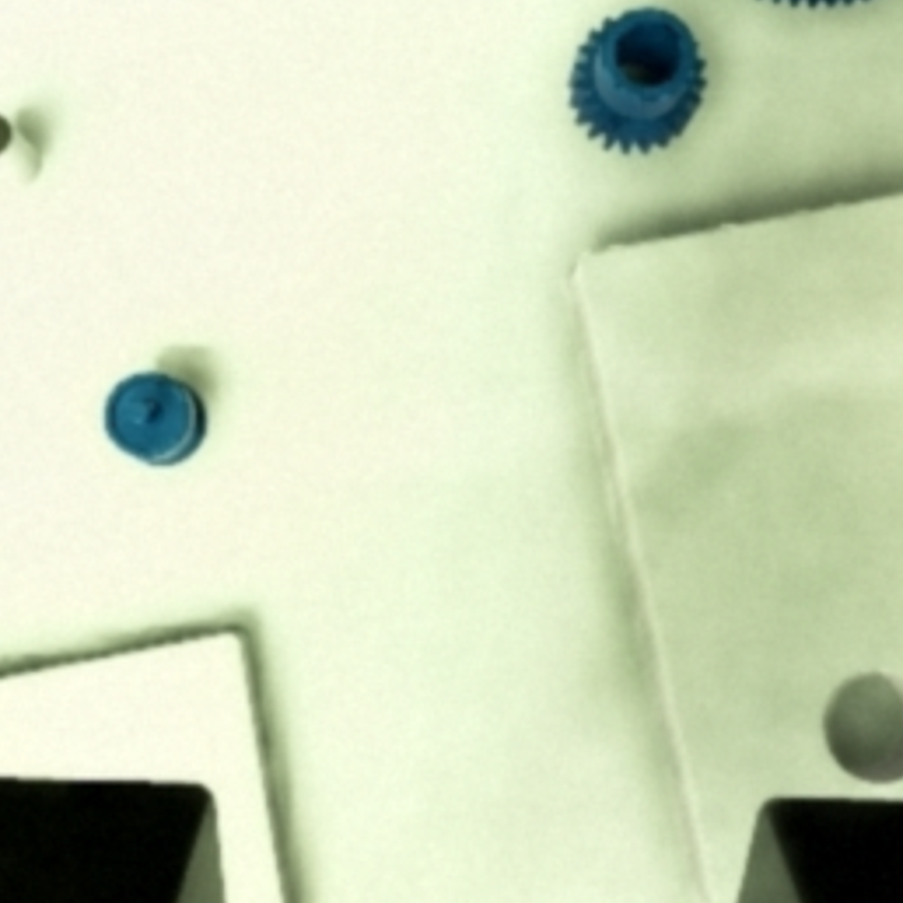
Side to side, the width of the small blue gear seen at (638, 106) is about 22 millimetres.
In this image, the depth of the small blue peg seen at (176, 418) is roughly 224 millimetres.
